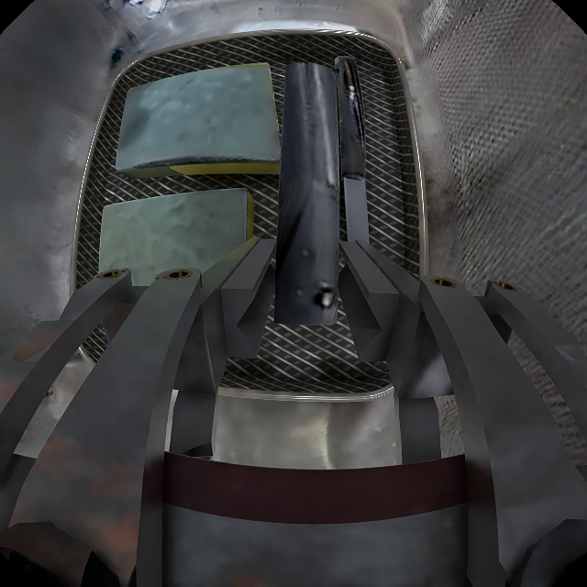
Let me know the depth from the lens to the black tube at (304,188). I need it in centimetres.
10.7 cm
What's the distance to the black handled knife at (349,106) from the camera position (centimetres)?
14.3 cm
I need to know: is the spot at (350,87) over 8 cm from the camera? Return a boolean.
true
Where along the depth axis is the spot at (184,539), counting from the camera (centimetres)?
1.2 cm
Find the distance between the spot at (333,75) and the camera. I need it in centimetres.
11.0 cm
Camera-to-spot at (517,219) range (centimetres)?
8.6 cm
